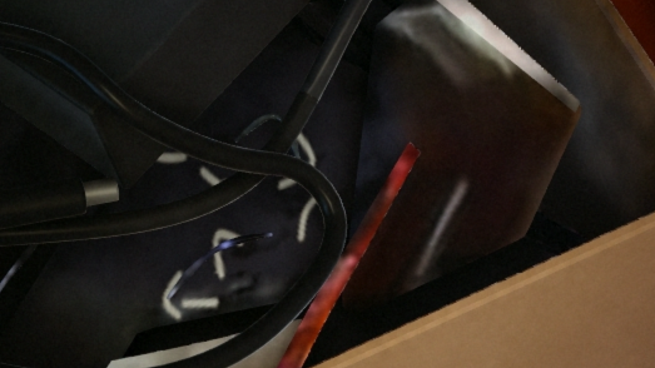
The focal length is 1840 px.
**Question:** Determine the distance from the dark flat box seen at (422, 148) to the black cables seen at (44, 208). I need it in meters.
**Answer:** 0.109 m

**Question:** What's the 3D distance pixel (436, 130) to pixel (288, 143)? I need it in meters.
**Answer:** Around 0.059 m.

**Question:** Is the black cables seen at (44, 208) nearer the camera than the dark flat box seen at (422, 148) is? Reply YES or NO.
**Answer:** YES

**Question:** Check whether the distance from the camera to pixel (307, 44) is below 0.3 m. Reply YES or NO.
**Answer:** NO

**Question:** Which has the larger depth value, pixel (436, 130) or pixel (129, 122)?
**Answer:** Probably pixel (436, 130).

